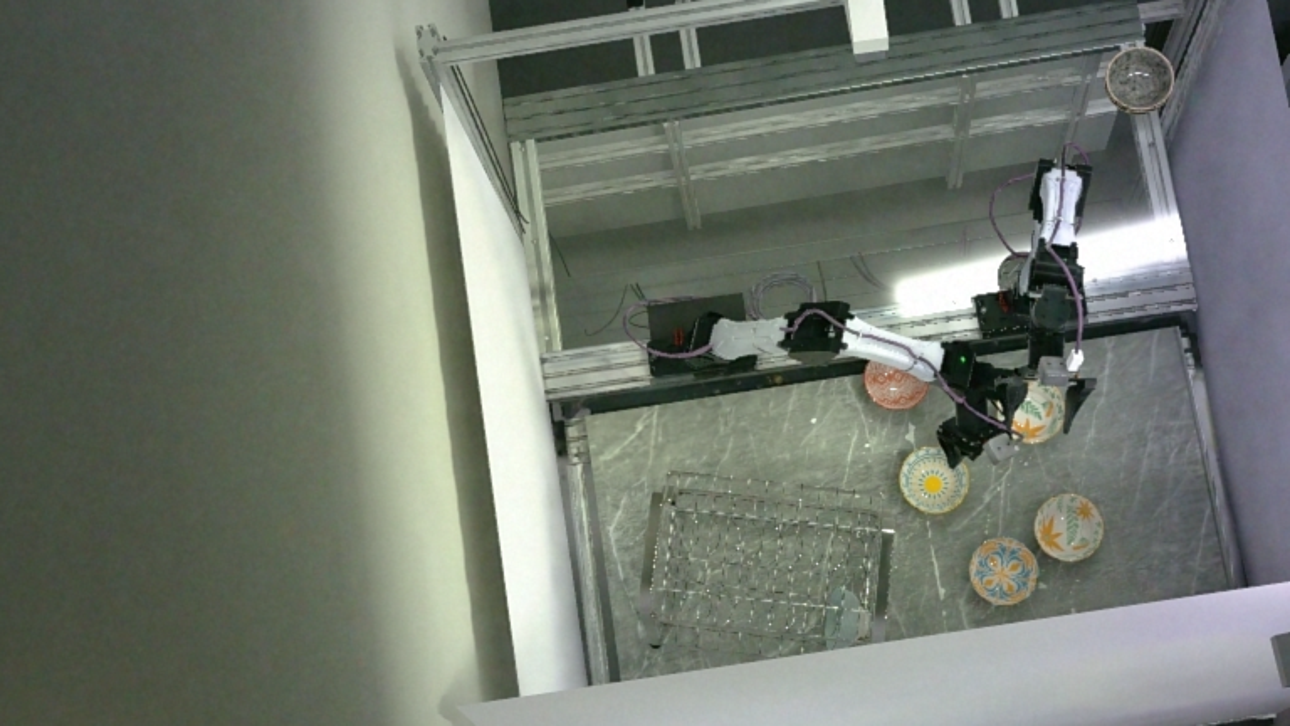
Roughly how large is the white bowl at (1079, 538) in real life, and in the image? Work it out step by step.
True size ≈ 12.0 cm
Edges: (1034, 527), (1103, 527)
Size in pixels = 1103 - 1034 = 69 px
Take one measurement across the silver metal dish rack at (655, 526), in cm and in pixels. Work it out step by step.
True size ≈ 40.0 cm
Edges: (643, 557), (890, 580)
Size in pixels = √((890 - 643)² + (580 - 557)²) = 248 px
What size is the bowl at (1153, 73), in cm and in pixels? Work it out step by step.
True size ≈ 12.5 cm
Edges: (1105, 78), (1174, 78)
Size in pixels = 1174 - 1105 = 69 px
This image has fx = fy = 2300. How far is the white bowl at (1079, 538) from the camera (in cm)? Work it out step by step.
Distance from the camera = focal length × true size / size in pixels = 2300 × 12.0 / 69 = 400.0 cm
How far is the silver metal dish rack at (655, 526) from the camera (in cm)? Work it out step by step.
Distance from the camera = focal length × true size / size in pixels = 2300 × 40.0 / 248 = 371.0 cm
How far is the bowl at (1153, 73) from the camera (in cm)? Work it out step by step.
Distance from the camera = focal length × true size / size in pixels = 2300 × 12.5 / 69 = 416.7 cm
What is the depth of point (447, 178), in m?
3.874
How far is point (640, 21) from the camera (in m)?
3.405
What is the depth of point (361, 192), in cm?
289.3
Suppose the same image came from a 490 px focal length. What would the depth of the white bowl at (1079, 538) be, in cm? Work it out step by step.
Distance from the camera = focal length × true size / size in pixels = 490 × 12.0 / 69 = 85.2 cm
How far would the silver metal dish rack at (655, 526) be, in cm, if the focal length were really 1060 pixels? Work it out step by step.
Distance from the camera = focal length × true size / size in pixels = 1060 × 40.0 / 248 = 171.0 cm
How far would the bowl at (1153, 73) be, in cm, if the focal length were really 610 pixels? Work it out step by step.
Distance from the camera = focal length × true size / size in pixels = 610 × 12.5 / 69 = 110.5 cm
